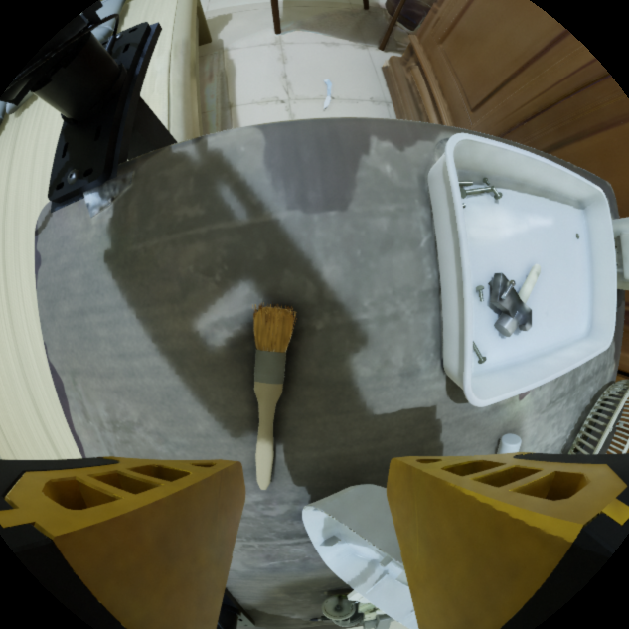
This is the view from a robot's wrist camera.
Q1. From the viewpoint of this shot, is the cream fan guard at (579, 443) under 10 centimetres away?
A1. no

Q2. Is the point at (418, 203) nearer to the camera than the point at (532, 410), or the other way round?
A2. Pretty sure it's the point at (418, 203).

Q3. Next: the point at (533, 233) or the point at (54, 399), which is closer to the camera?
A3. The point at (533, 233).

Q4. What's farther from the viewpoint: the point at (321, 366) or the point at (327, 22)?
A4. The point at (327, 22) sits farther back.

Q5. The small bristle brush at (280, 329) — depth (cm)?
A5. Looks like 14.8 centimetres.

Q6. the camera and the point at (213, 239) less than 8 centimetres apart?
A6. no

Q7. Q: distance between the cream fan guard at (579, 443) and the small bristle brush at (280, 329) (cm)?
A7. The distance is about 43.9 centimetres.

